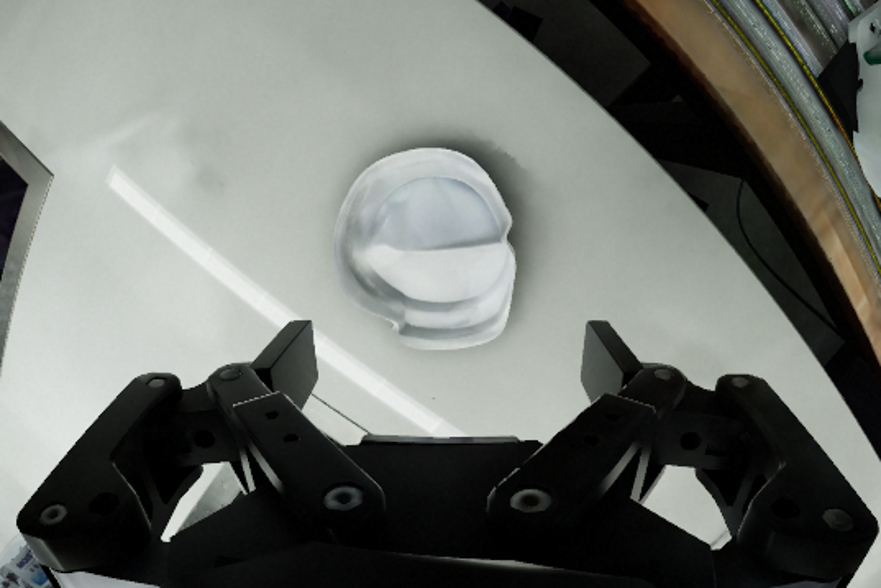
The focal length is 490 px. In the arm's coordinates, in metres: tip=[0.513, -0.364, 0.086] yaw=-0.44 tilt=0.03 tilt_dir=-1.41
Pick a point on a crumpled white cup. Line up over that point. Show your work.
Crumpled white cup: pixel (445, 240)
Spot straight below the gripper: (448, 281)
Offset right in the image ≈ -0.001 m
Offset up in the image ≈ 0.021 m
Image right, in the arm's axes = (cos(yaw), sin(yaw)) = (cos(-0.44), sin(-0.44)) = (0.905, -0.426)
Image up, in the arm's axes = (-sin(yaw), cos(yaw)) = (0.426, 0.905)
Move = offset right · image right + offset up · image up = -0.001 · (0.905, -0.426) + 0.021 · (0.426, 0.905) = (0.008, 0.019) m
Target = tip + move = (0.513, -0.364) + (0.008, 0.019) = (0.521, -0.345) m
Length of the move = √(0.008² + 0.019²) = 0.021 m
Lined up to begin with (within 0.02 m)? 0.021 ≥ 0.02, so no
